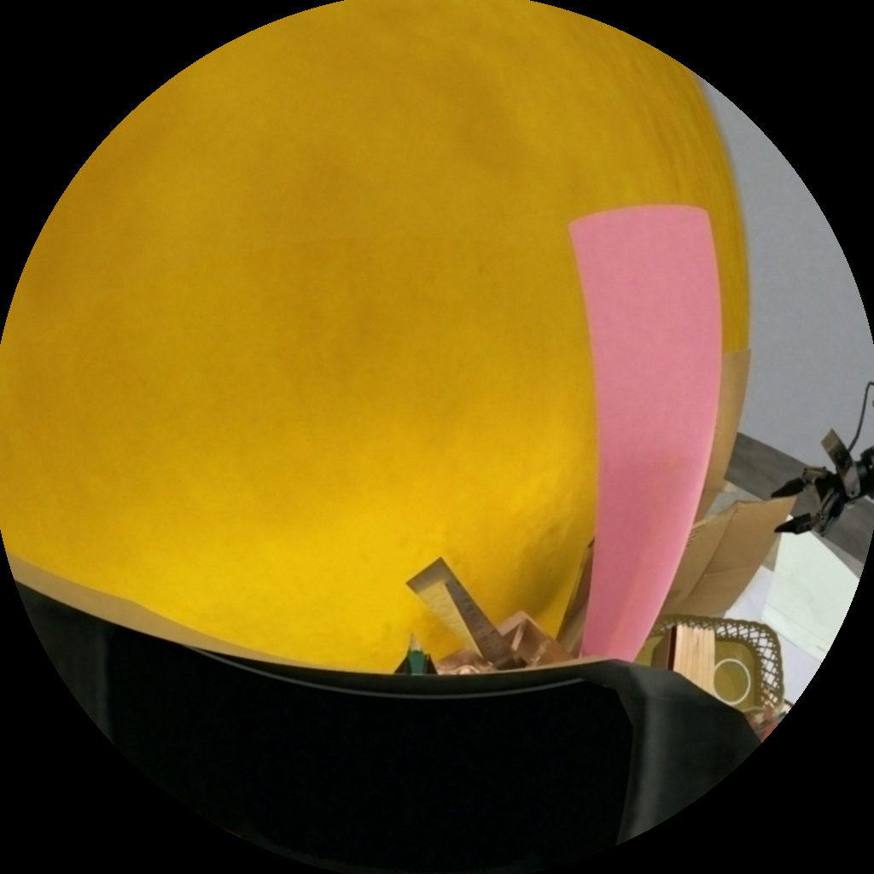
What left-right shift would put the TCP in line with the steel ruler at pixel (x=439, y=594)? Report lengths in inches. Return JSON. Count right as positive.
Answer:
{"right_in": 0.4}
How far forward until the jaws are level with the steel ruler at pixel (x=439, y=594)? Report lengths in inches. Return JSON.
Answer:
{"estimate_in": 2.0}
